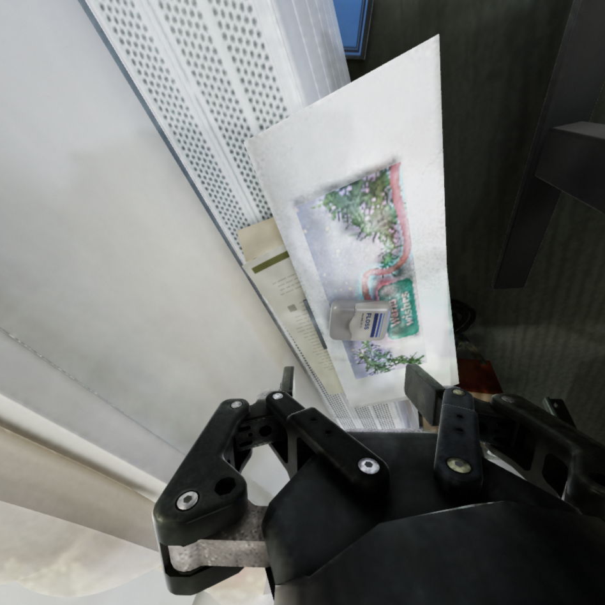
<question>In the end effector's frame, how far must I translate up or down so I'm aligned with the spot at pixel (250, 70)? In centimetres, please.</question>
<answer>20.3cm up</answer>
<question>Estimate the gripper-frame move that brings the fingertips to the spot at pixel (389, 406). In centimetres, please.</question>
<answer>10.7cm to the right, 14.4cm down, 19.6cm forward</answer>
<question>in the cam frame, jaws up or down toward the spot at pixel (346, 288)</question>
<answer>up</answer>
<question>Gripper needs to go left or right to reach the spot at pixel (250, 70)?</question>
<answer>left</answer>
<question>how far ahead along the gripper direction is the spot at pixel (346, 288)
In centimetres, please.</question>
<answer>6.5cm</answer>
